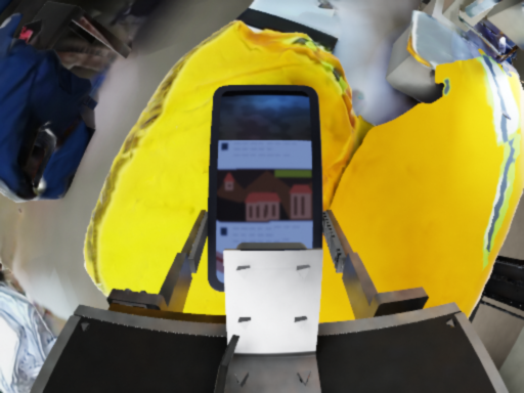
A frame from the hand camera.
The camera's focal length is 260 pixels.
Estimate the gripper-frame move that brings the fingertips to the sewing machine cloth plate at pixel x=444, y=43. Roughly is fine. Right 25cm, then up 17cm, then forward 16cm
